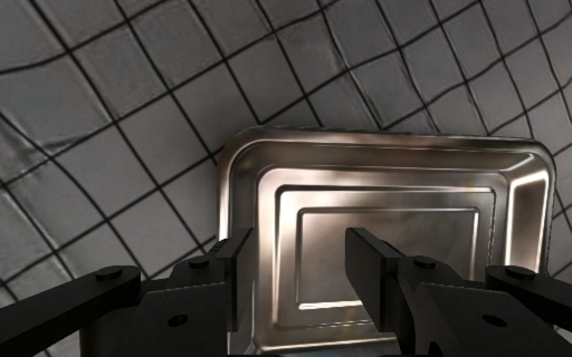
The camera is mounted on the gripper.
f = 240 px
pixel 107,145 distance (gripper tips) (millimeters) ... 139
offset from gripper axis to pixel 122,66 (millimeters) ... left by 108 and up by 99
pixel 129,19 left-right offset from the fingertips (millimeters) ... left by 103
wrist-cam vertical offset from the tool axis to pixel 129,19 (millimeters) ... up by 127
